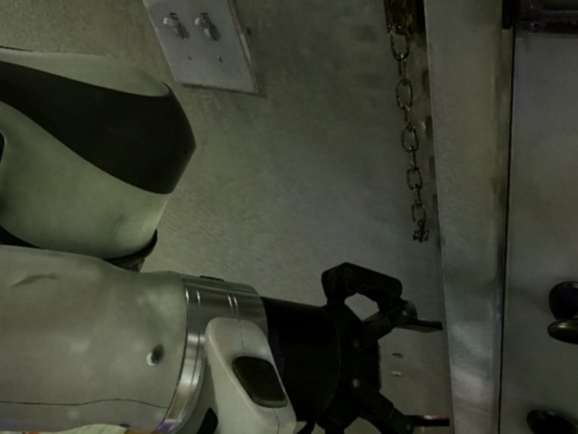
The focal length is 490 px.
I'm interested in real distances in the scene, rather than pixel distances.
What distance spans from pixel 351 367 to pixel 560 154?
19.9 centimetres

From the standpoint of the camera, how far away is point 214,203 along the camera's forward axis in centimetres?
67.9

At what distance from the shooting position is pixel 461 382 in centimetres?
53.7

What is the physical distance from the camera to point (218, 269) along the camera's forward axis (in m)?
0.818

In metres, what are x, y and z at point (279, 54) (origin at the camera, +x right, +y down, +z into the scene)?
(-0.008, -0.140, 0.428)

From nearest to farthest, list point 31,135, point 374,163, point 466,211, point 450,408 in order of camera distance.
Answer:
point 31,135, point 466,211, point 374,163, point 450,408

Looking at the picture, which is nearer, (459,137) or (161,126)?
(161,126)

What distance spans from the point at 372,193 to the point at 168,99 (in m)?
0.234

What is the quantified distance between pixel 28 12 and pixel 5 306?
0.595 m

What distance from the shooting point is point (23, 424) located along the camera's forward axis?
0.227 m

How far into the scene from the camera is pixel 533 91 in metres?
0.305

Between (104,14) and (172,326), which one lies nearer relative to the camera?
(172,326)

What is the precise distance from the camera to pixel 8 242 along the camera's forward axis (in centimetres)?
28.0

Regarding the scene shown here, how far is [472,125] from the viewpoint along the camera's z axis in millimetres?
334

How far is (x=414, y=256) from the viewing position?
1.577ft

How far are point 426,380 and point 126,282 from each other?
47.6 cm

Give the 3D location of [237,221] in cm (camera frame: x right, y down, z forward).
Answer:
(-7.0, 0.7, 67.1)
